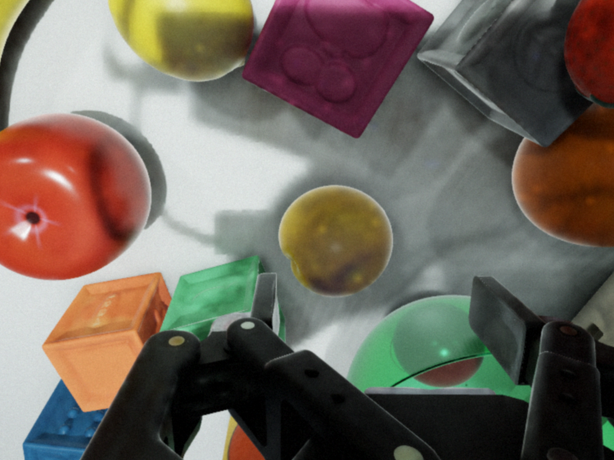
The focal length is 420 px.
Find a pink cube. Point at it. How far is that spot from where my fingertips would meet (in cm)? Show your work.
Where the fingertips would meet: at (367, 285), depth ≈ 17.1 cm
Pink cube: at (345, 29), depth ≈ 15.5 cm
Ahead = object depth − fingertip depth = 15.5 − 17.1 = -1.6 cm
Right of the fingertips ≈ -1.1 cm
Down from the fingertips ≈ -9.9 cm
Total distance = √(ahead² + right² + down²) = √((-1.6)² + (-1.1)² + (-9.9)²) = 10.1 cm
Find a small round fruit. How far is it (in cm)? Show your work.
Location: (331, 236)
Opposite edges: (312, 189), (362, 290)
Span in pixels = √((362 − 312)² + (290 − 189)²) = 113 px
Real span ≈ 5.7 cm
Distance = focal length × real span ÷ span in pixels = 420 × 5.7 ÷ 113 = 21.2 cm
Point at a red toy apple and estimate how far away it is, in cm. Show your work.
Location: (87, 216)
Opposite edges: (9, 126), (103, 266)
Span in pixels = √((103 − 9)² + (266 − 126)²) = 169 px
Real span ≈ 6.9 cm
Distance = focal length × real span ÷ span in pixels = 420 × 6.9 ÷ 169 = 17.1 cm
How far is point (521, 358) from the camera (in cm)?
12.7
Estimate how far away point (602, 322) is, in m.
0.261
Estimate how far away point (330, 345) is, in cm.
29.3
